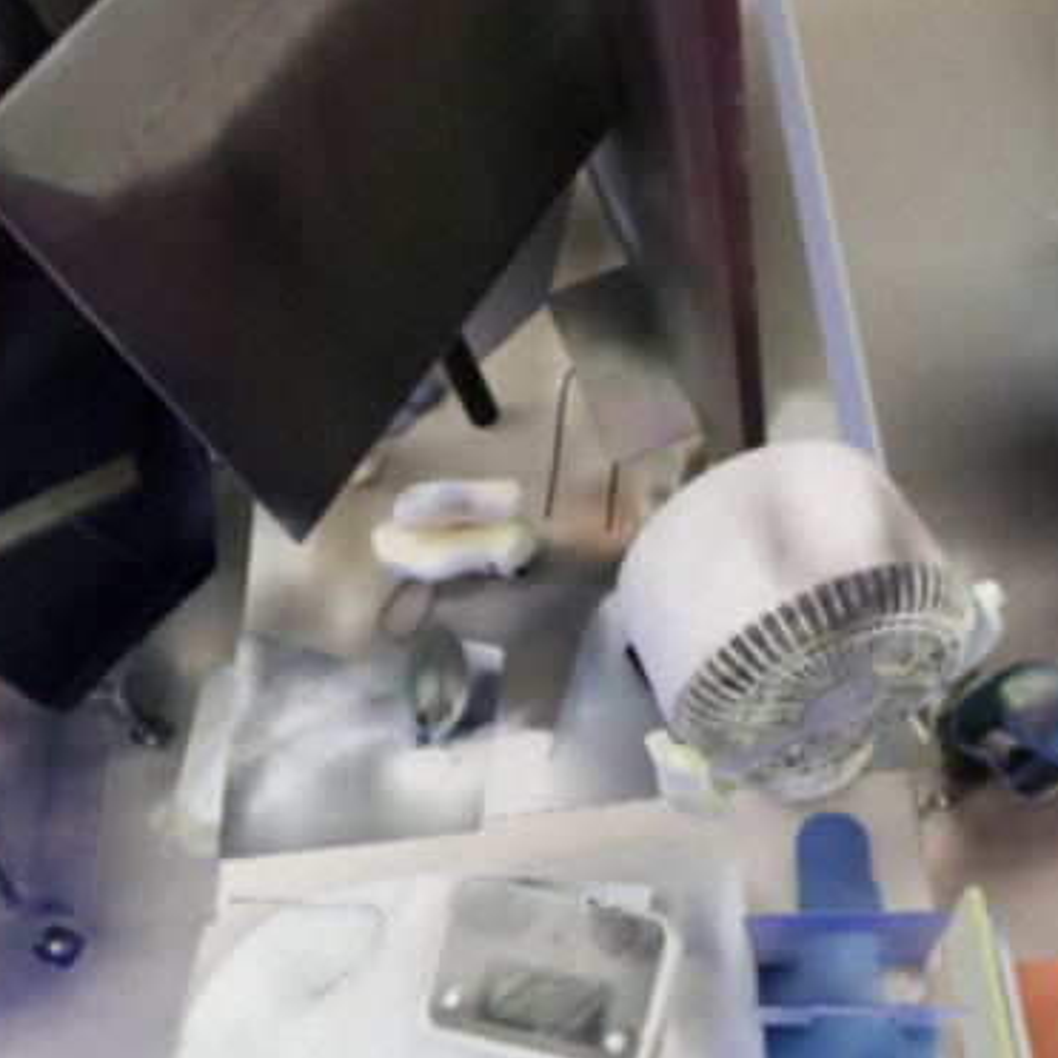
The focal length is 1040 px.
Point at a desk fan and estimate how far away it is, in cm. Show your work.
Pixel: (822, 594)
Opposite edges: (644, 743), (907, 505)
Size in pixels = sqrt((907 - 644)^2 + (743 - 505)^2) = 355 px
Actual size ≈ 22.2 cm
Distance = focal length * actual size / size in pixels = 1040 * 22.2 / 355 = 65.0 cm
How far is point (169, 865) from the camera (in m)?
1.737
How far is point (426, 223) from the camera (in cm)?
67.7
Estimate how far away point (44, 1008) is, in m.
1.669
